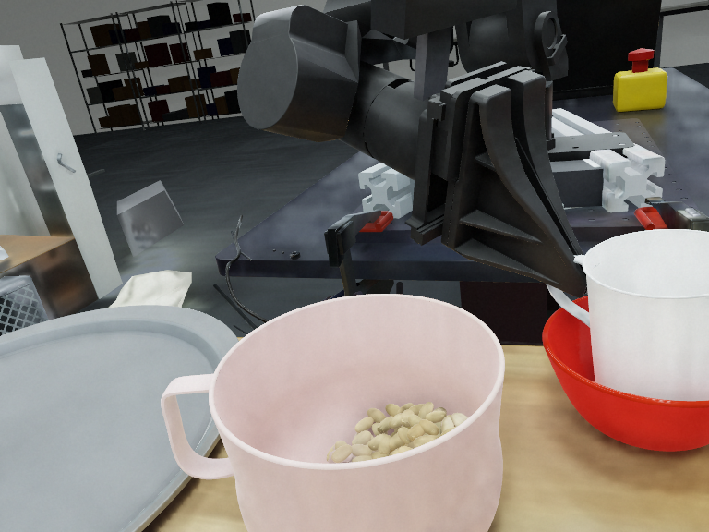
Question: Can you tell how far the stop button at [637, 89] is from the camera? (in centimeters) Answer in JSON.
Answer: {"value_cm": 88.4}

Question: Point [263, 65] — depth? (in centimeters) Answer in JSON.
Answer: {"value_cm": 31.1}

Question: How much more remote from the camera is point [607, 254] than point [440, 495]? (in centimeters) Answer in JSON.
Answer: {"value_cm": 9.7}

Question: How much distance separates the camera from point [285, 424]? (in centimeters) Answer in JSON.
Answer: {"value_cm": 29.4}

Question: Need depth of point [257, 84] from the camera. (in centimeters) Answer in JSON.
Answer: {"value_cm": 31.5}

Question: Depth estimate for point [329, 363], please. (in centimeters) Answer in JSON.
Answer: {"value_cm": 29.9}

